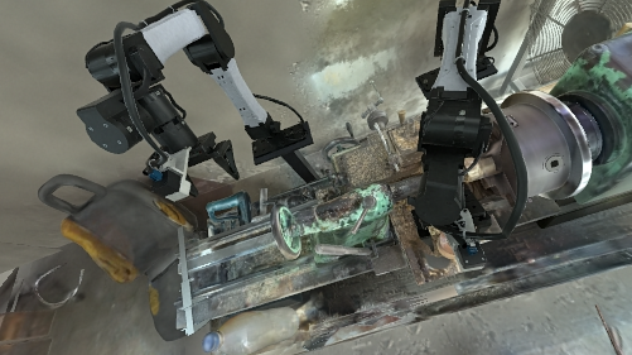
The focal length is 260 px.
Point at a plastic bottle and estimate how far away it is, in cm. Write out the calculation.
Position in the image: (268, 329)
Edges: (248, 312), (262, 348)
Size in the image = sqrt((262 - 248)^2 + (348 - 312)^2) = 39 px
Real size: about 9.4 cm
Distance = focal length * real size / size in the image = 260 * 9.4 / 39 = 62.7 cm
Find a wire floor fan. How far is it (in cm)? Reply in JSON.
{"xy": [592, 33], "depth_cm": 100.5}
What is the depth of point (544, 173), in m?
0.413
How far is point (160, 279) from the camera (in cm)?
176.5
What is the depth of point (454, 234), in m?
0.373
